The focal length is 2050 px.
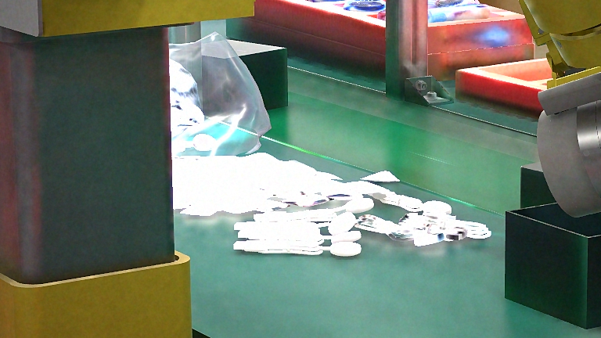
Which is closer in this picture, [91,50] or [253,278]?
[91,50]

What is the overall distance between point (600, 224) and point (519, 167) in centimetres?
51.8

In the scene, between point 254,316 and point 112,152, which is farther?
point 254,316

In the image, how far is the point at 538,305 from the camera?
64.95 inches

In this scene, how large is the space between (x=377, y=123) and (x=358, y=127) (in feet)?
0.12

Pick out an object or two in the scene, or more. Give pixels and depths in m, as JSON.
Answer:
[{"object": "metal post", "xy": [412, 19], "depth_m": 2.621}]

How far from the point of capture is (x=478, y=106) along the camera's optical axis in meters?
2.59

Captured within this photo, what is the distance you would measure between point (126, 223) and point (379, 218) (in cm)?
45.5

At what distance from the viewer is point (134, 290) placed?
1.50m

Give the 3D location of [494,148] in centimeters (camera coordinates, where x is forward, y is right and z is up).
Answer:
(234.0, 22.2, 2.4)

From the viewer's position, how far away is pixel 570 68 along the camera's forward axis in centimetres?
170.2

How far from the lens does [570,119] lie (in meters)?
1.29

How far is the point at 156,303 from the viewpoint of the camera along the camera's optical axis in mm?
1506

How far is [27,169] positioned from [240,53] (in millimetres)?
1119

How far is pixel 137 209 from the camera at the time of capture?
4.902ft

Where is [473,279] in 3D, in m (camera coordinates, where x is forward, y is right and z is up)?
(1.746, 0.148, -0.094)

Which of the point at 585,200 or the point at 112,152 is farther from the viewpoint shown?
the point at 112,152

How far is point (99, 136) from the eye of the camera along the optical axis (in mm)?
1468
